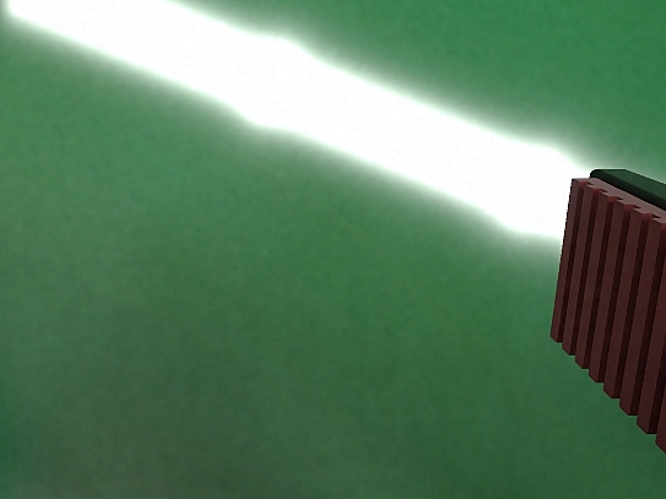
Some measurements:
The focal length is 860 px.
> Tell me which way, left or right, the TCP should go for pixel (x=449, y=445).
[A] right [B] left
[A] right
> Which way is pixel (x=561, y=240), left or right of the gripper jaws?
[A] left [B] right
[B] right
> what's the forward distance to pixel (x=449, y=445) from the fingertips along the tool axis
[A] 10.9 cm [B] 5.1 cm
[B] 5.1 cm
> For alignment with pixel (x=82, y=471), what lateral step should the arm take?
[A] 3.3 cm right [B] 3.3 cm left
[B] 3.3 cm left
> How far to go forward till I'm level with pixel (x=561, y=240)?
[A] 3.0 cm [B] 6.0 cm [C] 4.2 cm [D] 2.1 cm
[B] 6.0 cm
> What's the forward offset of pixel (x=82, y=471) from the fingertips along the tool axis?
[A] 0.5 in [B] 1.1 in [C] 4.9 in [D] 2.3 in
[D] 2.3 in
